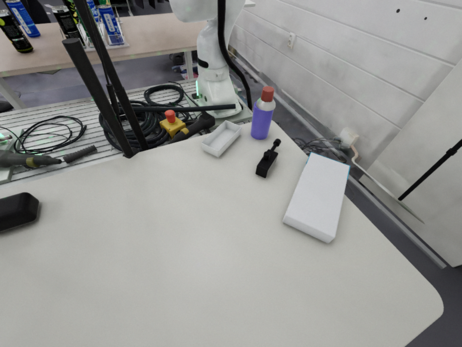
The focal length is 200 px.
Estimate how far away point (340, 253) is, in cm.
40.0
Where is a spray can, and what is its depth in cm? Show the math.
Pixel: (265, 107)
Opposite edges: (256, 139), (269, 86)
Span in pixels = √((269 − 256)² + (139 − 86)²) = 55 px
Real span ≈ 15.2 cm
Distance from the camera = focal length × real span ÷ span in pixels = 200 × 15.2 ÷ 55 = 55.3 cm
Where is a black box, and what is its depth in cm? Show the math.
Pixel: (19, 204)
Opposite edges: (13, 194), (22, 224)
Span in pixels = √((22 − 13)² + (224 − 194)²) = 31 px
Real span ≈ 6.5 cm
Distance from the camera = focal length × real span ÷ span in pixels = 200 × 6.5 ÷ 31 = 41.9 cm
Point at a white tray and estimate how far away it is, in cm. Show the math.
Pixel: (222, 136)
Opposite edges: (214, 130), (229, 145)
Span in pixels = √((229 − 214)² + (145 − 130)²) = 21 px
Real span ≈ 6.4 cm
Distance from the camera = focal length × real span ÷ span in pixels = 200 × 6.4 ÷ 21 = 61.0 cm
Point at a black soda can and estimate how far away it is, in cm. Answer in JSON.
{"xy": [69, 27], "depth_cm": 79.3}
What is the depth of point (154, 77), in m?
2.607
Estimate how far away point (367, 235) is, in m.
0.426
